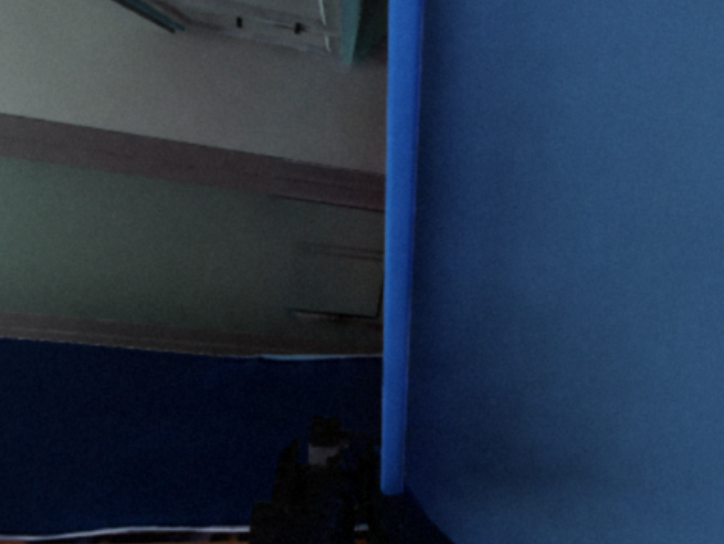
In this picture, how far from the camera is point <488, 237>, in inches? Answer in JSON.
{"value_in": 2.9}
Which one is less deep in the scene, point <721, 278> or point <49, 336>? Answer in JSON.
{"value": "point <721, 278>"}
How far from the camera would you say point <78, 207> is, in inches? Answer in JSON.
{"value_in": 53.4}
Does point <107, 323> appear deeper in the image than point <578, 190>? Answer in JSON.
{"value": true}
